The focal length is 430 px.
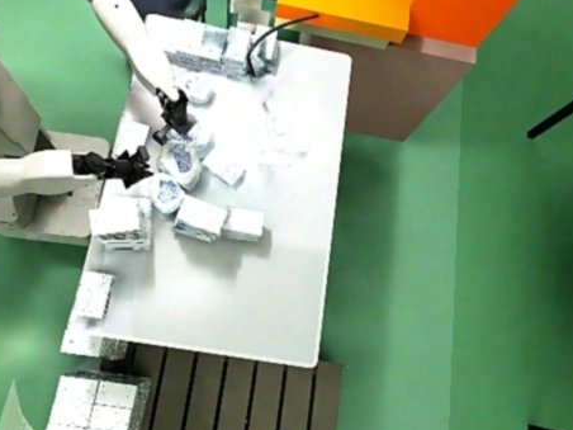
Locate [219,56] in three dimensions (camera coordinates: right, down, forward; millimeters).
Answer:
(-243, -563, 1561)

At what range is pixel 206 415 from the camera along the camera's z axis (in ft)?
6.03

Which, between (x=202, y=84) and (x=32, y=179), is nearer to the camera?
(x=32, y=179)

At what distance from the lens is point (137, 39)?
3.911 ft

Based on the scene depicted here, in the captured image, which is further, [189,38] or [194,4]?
[194,4]

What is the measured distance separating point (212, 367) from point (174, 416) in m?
0.26

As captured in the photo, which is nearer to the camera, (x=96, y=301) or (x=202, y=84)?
(x=96, y=301)

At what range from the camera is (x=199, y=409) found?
184.0 centimetres

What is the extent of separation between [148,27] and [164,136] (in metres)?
0.53

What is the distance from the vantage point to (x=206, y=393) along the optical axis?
186.3 centimetres

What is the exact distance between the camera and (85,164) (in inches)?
45.58

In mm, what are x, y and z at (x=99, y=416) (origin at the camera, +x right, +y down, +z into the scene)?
(-674, 724, 1459)

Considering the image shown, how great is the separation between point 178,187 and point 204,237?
0.646 feet

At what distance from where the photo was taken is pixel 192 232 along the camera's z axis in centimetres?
138.4

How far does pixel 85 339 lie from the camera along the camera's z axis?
147.7 centimetres

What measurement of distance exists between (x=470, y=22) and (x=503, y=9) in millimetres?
119

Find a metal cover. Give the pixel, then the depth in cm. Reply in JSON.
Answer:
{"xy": [96, 280], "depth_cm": 131.7}

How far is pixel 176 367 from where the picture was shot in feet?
6.16
